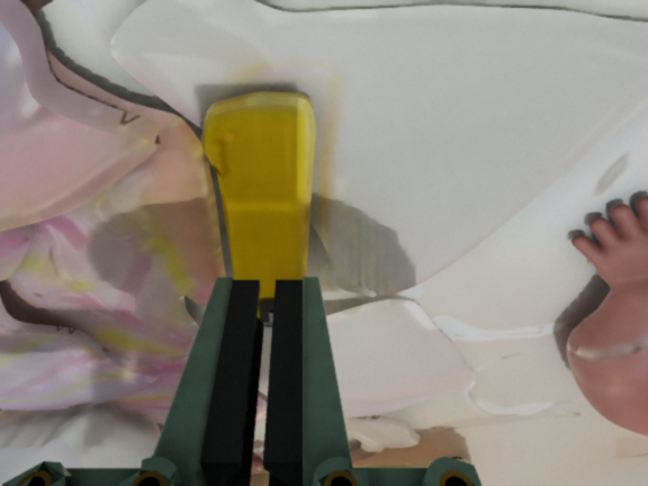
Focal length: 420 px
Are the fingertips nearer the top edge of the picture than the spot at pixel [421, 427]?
Yes.
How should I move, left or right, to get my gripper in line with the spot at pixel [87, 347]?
Left.
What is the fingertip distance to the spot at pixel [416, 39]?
3.3 inches.
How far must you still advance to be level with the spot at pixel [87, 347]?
1.2 inches.
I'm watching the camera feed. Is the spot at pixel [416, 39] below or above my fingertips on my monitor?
Above.
